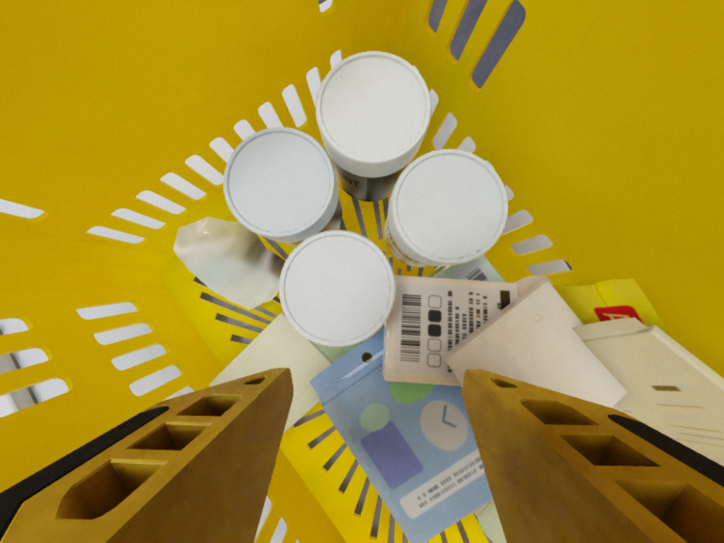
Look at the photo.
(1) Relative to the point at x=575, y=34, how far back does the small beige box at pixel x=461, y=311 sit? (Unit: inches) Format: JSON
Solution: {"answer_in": 2.2}
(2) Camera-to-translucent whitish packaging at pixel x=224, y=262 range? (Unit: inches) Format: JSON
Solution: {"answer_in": 5.0}
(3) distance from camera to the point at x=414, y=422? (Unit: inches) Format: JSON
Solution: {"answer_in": 5.1}
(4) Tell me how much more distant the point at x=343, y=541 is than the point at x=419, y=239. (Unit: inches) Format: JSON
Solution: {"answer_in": 2.0}
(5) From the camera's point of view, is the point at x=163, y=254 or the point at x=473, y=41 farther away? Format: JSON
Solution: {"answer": "point at x=163, y=254"}
